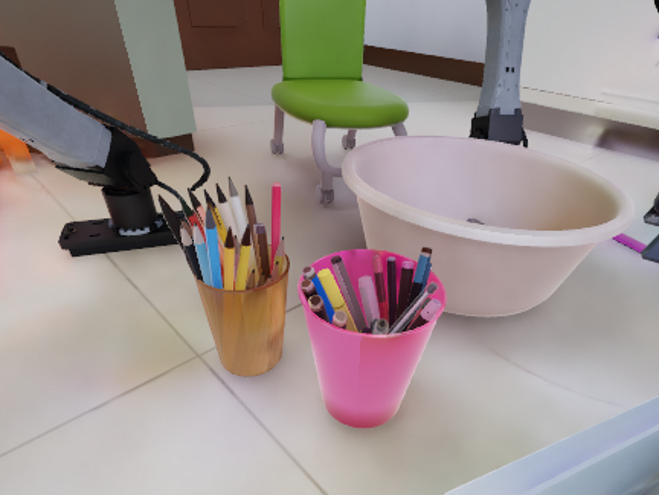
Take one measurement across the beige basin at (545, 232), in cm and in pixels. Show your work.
Physical size ≈ 26.6 cm
Opposite edges: (360, 208), (593, 247)
Size in pixels = √((593 − 360)² + (247 − 208)²) = 236 px
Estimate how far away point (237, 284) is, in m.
0.325
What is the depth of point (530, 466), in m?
0.148
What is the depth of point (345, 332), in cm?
26.6
